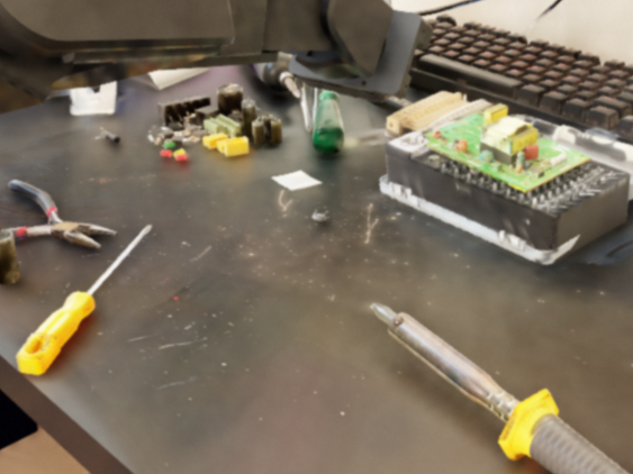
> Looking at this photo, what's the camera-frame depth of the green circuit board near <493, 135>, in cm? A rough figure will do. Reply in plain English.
Roughly 64 cm from the viewpoint.
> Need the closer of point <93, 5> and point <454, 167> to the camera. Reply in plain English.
Point <93, 5> is closer.
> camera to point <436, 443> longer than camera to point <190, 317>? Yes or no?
No
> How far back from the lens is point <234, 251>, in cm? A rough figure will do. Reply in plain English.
That's 65 cm.
